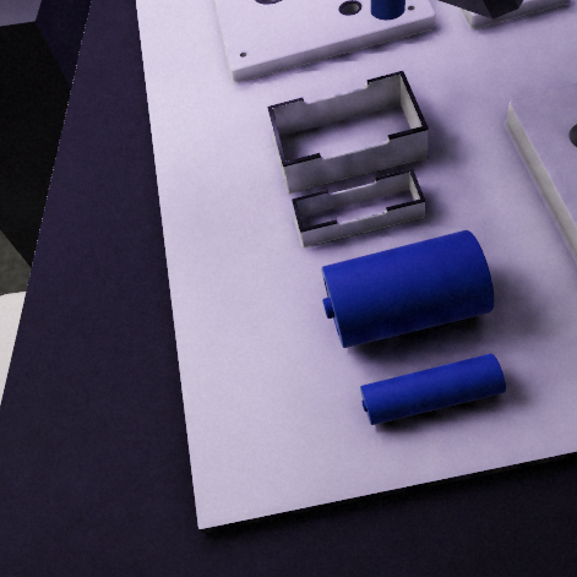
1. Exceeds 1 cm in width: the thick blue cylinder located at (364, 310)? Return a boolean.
True
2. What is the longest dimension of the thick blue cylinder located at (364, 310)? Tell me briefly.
That's around 6.2 cm.
